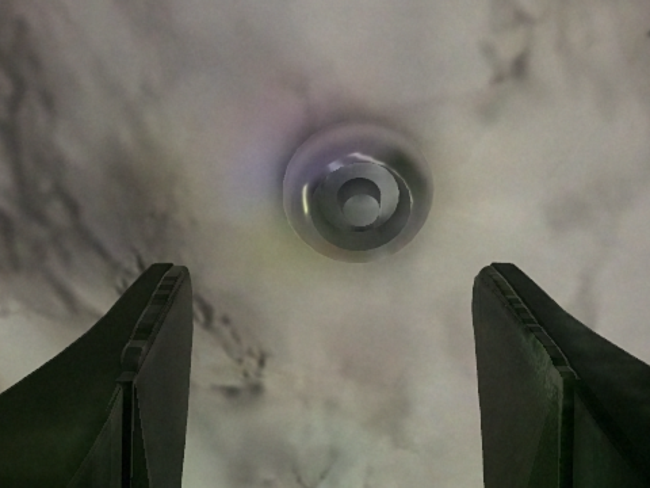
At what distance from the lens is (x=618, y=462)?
0.275 ft

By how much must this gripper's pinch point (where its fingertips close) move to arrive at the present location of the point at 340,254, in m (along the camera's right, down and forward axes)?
(0.003, -0.017, 0.022)

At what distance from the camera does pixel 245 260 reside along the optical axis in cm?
17.9

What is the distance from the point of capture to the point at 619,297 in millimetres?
190

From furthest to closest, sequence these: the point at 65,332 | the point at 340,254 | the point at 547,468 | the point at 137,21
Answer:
the point at 65,332, the point at 340,254, the point at 137,21, the point at 547,468

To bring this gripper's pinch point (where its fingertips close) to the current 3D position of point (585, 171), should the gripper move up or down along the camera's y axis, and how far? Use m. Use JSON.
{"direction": "up", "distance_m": 0.036}

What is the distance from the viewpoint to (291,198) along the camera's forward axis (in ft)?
0.527

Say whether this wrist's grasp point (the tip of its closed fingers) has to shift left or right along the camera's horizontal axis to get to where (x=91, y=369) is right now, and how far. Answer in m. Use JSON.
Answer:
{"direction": "left", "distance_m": 0.032}

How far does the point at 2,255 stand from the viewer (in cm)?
17.5

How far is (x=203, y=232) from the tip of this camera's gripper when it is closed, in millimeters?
47

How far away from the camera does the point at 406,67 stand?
0.155m

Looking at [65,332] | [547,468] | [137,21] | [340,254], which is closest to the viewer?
[547,468]

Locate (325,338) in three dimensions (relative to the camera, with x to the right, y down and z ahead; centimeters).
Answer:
(0.0, 2.5, 19.3)

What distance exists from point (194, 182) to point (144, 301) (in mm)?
54

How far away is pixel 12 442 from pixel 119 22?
0.095 metres

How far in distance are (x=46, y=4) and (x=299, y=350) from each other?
0.103 m

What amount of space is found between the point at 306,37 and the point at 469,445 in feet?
0.420

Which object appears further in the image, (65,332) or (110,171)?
(65,332)

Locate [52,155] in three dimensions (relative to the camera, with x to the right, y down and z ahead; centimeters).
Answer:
(-6.1, -2.0, 16.2)

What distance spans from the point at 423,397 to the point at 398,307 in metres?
0.033

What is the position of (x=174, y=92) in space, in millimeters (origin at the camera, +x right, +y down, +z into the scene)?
(-32, -32, 156)

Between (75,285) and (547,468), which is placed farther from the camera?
(75,285)

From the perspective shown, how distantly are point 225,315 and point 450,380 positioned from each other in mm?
64

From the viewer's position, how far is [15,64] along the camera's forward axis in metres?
0.151

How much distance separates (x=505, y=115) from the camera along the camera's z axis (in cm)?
16.2

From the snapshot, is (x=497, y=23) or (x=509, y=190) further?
(x=509, y=190)

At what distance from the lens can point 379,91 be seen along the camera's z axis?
0.158 metres
